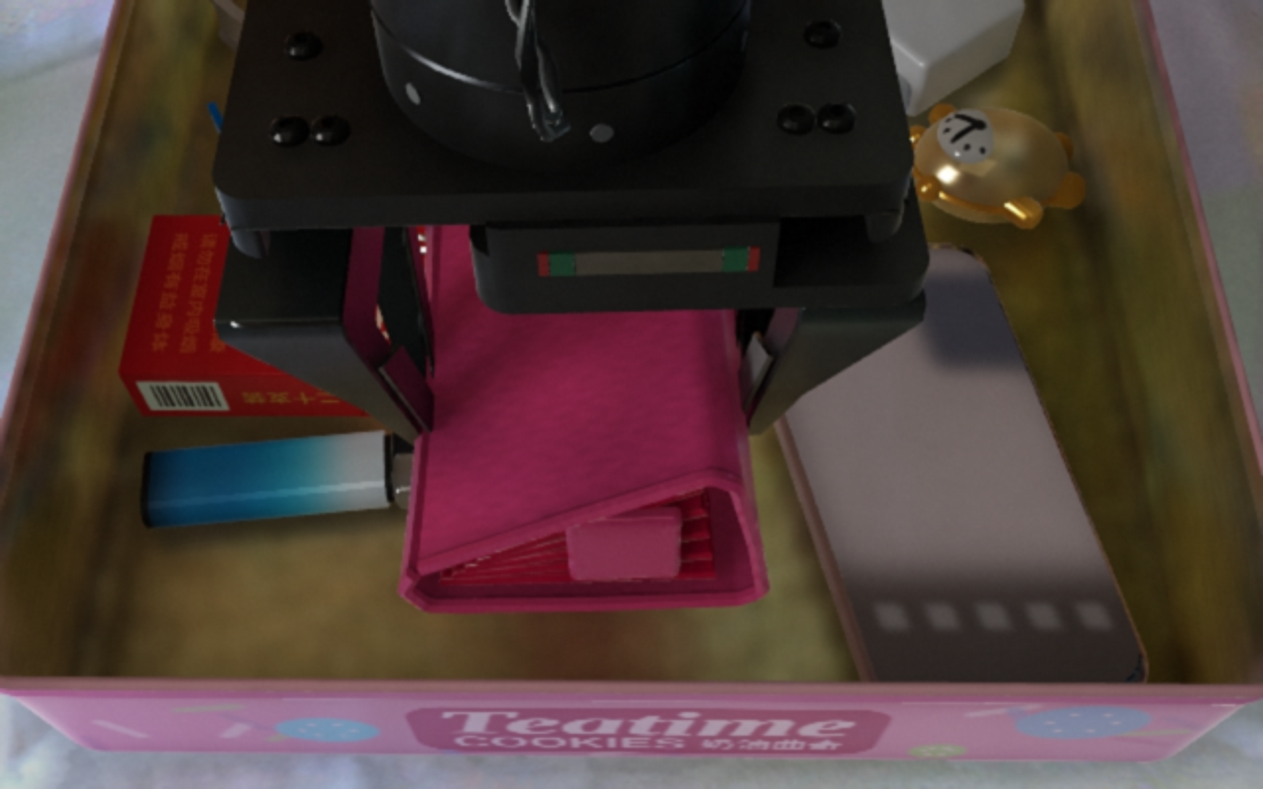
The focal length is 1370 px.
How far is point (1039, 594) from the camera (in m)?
0.35
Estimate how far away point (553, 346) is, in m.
0.27
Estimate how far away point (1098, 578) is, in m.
0.35
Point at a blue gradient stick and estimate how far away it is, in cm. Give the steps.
Location: (354, 468)
Edges: (273, 440), (280, 516)
Span in pixels = √((280 − 273)² + (516 − 440)²) = 76 px
True span ≈ 2.1 cm
Distance from the camera = focal length × true span / span in pixels = 1370 × 2.1 / 76 = 37.9 cm
